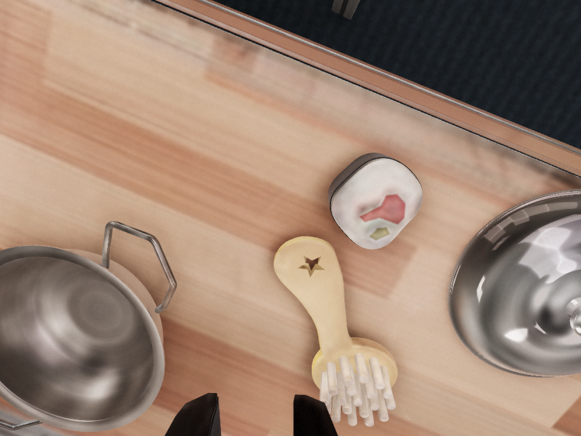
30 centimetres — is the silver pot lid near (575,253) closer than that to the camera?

yes

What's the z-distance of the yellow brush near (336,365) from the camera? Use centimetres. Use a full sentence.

The yellow brush near (336,365) appears at a camera distance of 15.2 centimetres.

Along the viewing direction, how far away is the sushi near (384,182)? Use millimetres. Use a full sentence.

From the lens, the sushi near (384,182) is about 117 millimetres away.

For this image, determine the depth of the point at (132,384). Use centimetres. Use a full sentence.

Relative to the camera, the point at (132,384) sits at a depth of 16.2 centimetres.

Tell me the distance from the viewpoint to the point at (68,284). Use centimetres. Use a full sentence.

Seen from the camera, the point at (68,284) lies at a depth of 16.2 centimetres.

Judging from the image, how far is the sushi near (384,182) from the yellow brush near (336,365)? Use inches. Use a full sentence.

The distance of the sushi near (384,182) from the yellow brush near (336,365) is about 3.5 inches.

